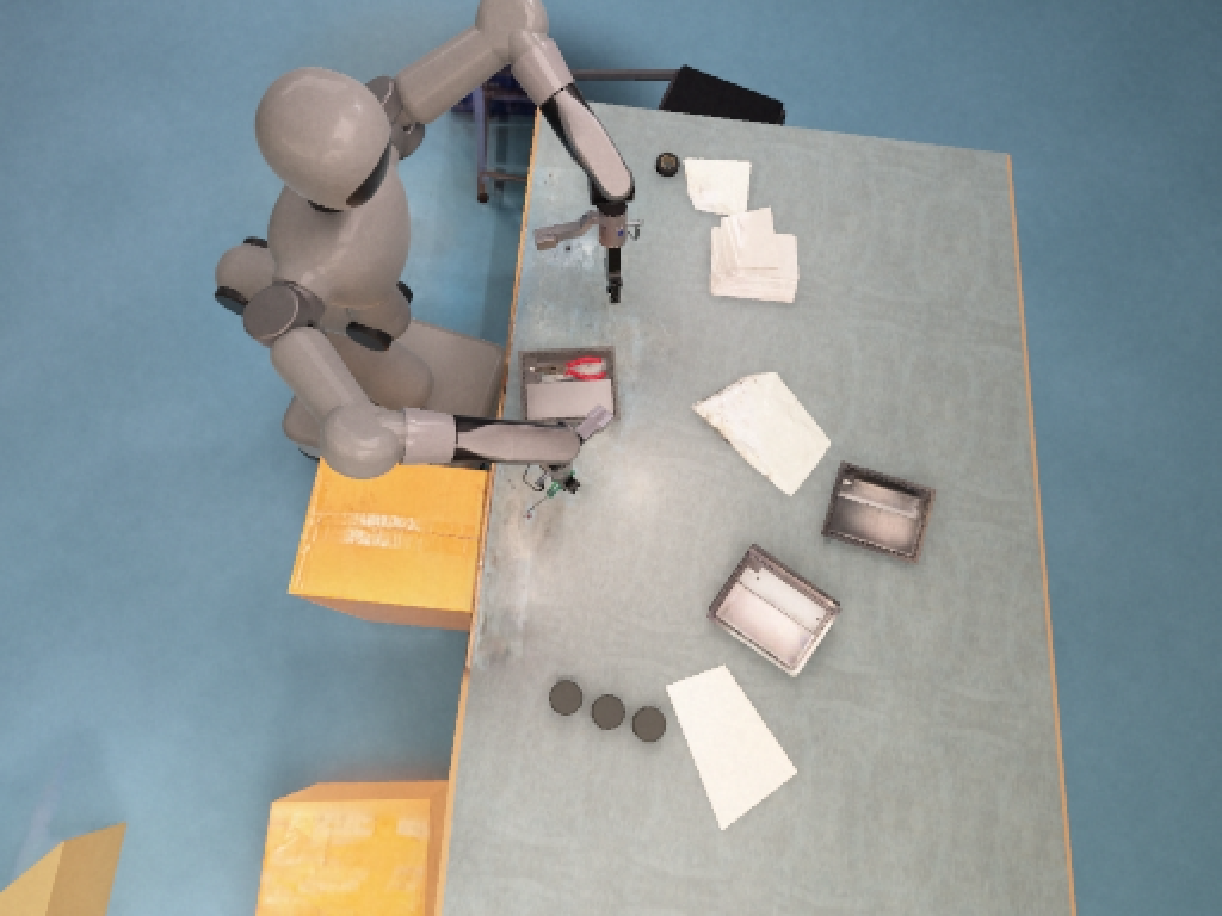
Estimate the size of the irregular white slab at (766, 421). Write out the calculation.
Real size ≈ 27.2 cm
Edges: (726, 386), (816, 465)
Size in the image = sqrt((816 - 726)^2 + (465 - 386)^2) = 120 px
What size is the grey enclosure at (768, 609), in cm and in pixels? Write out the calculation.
Real size ≈ 21.8 cm
Edges: (728, 583), (818, 643)
Size in the image = sqrt((818 - 728)^2 + (643 - 583)^2) = 108 px
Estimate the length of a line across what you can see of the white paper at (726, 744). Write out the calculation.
Real size ≈ 16.4 cm
Edges: (694, 757), (768, 728)
Size in the image = sqrt((768 - 694)^2 + (757 - 728)^2) = 79 px
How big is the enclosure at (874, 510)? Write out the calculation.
Real size ≈ 21.9 cm
Edges: (830, 497), (926, 527)
Size in the image = sqrt((926 - 830)^2 + (527 - 497)^2) = 101 px
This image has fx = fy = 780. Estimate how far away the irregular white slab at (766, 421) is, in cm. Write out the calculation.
Depth = focal length * real size / size in the image = 780 * 27.2 / 120 = 176.8 cm
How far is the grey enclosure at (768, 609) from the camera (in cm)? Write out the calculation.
Depth = focal length * real size / size in the image = 780 * 21.8 / 108 = 157.4 cm
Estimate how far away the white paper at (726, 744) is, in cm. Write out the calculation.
Depth = focal length * real size / size in the image = 780 * 16.4 / 79 = 161.9 cm
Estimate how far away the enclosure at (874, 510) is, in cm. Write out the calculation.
Depth = focal length * real size / size in the image = 780 * 21.9 / 101 = 169.1 cm
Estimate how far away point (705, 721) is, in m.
1.59
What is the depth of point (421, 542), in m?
1.73
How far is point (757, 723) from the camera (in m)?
1.60
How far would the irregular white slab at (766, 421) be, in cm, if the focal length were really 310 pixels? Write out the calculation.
Depth = focal length * real size / size in the image = 310 * 27.2 / 120 = 70.3 cm
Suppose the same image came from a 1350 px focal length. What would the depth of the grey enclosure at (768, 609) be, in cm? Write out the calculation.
Depth = focal length * real size / size in the image = 1350 * 21.8 / 108 = 272.5 cm
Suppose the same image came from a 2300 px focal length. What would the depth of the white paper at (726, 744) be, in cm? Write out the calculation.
Depth = focal length * real size / size in the image = 2300 * 16.4 / 79 = 477.5 cm
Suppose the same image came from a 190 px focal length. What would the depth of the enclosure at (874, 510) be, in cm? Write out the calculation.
Depth = focal length * real size / size in the image = 190 * 21.9 / 101 = 41.2 cm
